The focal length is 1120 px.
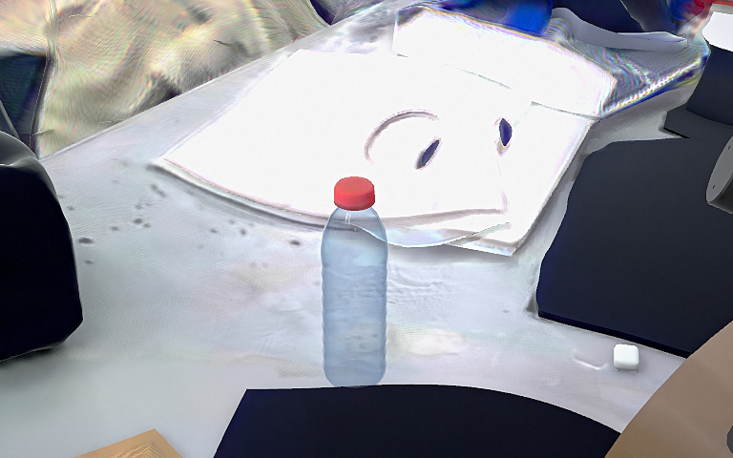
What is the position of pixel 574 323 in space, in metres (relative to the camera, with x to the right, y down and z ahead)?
(0.233, 0.107, 1.260)

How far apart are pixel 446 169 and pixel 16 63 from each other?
0.885 metres

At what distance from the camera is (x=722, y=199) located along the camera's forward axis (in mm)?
1000

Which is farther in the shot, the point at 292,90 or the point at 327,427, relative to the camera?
the point at 292,90

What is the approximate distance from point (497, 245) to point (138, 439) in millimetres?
517

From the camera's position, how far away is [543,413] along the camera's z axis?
3.649ft

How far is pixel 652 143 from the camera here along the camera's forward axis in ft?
5.466

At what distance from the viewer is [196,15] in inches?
84.36

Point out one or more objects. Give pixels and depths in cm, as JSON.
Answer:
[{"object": "white sheet", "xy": [514, 58], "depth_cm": 177.0}, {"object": "white templates", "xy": [290, 142], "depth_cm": 161.0}, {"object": "water bottle", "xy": [357, 336], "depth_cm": 111.7}]

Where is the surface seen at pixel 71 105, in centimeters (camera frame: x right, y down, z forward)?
(-52.6, -22.0, 200.1)

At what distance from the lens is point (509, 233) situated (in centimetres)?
140.4

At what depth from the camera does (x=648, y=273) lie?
134.5 cm

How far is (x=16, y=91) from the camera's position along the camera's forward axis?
6.610 feet

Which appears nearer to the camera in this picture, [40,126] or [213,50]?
[40,126]

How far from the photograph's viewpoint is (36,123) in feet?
6.459

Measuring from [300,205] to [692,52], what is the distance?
2.563ft

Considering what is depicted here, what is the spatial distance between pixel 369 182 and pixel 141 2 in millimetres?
1201

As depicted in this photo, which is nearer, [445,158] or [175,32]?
[445,158]
